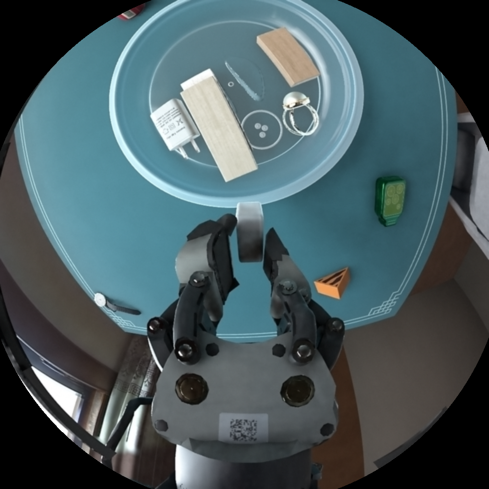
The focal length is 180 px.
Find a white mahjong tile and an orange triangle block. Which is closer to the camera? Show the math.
White mahjong tile: pixel (253, 217), depth: about 11.5 cm
Orange triangle block: pixel (334, 284), depth: about 23.3 cm
Comparison: 11.5 < 23.3
Closer: white mahjong tile
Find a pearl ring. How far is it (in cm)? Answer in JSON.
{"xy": [298, 98], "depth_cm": 10.8}
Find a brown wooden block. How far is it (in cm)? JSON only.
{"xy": [276, 48], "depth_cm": 8.6}
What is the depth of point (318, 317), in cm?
8.2
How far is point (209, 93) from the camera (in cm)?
10.4
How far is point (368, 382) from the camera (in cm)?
88.5
